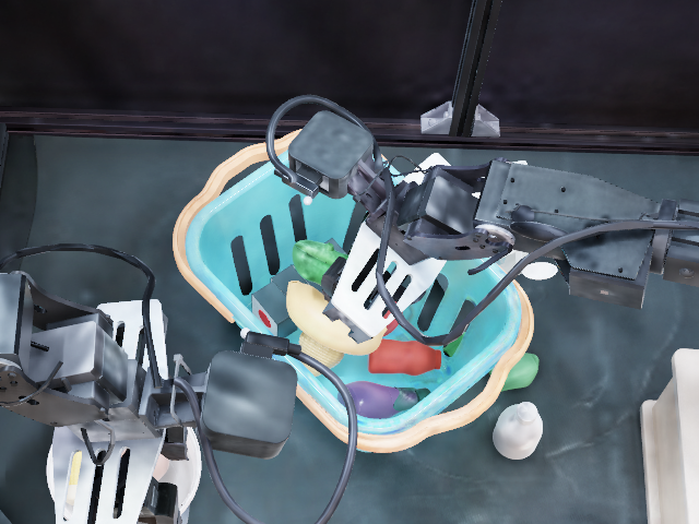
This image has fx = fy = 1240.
How far is the red toy near x=411, y=360 from me, looking through this camera?
1. 194 cm
2. 365 cm
3. 55 cm
4. 103 cm
Answer: 4. 103 cm
Given the spot at pixel x=25, y=211 and the spot at pixel x=604, y=282, return the one farther from the camera.
1. the spot at pixel x=604, y=282
2. the spot at pixel x=25, y=211
Answer: 2. the spot at pixel x=25, y=211
Which one is deeper in the image, the spot at pixel x=636, y=245 or the spot at pixel x=72, y=67?
1. the spot at pixel x=636, y=245
2. the spot at pixel x=72, y=67
Answer: 2. the spot at pixel x=72, y=67
Give the depth of the spot at pixel x=345, y=86 relative to the camera.
1. 114 cm
2. 55 cm
Answer: 1. 114 cm
What's the depth to the spot at pixel x=644, y=488?
1. 38 cm
2. 102 cm
3. 23 cm
4. 62 cm
Answer: 2. 102 cm
The spot at pixel x=335, y=471 is how far from the camera?
1. 101 cm
2. 199 cm
3. 51 cm
4. 391 cm
Answer: 1. 101 cm
Report the point-to-point distance between the spot at pixel x=604, y=282 and the red toy near x=411, y=360.
1. 8 cm
2. 16 cm
3. 32 cm
4. 4 cm
Answer: 3. 32 cm
